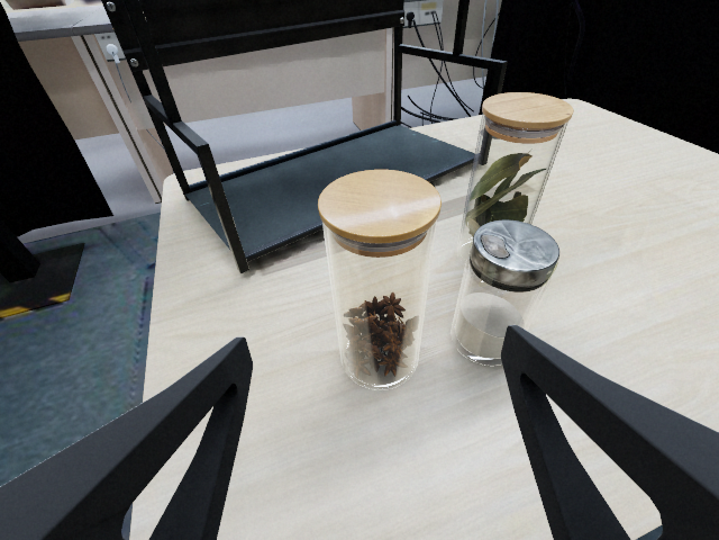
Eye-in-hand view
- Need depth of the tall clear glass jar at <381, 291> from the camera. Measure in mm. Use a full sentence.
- Relative to the camera, the tall clear glass jar at <381, 291> sits at a depth of 201 millimeters.
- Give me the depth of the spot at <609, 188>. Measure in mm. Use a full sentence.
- The z-distance from the camera to the spot at <609, 188> is 479 millimeters.
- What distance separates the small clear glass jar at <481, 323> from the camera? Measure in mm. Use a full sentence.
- From the lens, the small clear glass jar at <481, 323> is about 261 millimeters away.
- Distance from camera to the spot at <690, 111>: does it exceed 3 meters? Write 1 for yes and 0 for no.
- 0
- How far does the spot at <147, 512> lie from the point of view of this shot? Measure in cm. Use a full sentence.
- Along the camera's viewing axis, the spot at <147, 512> is 22.6 centimeters out.
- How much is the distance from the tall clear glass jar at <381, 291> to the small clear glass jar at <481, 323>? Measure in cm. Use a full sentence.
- As the crow flies, the tall clear glass jar at <381, 291> to the small clear glass jar at <481, 323> is 10.2 centimeters.
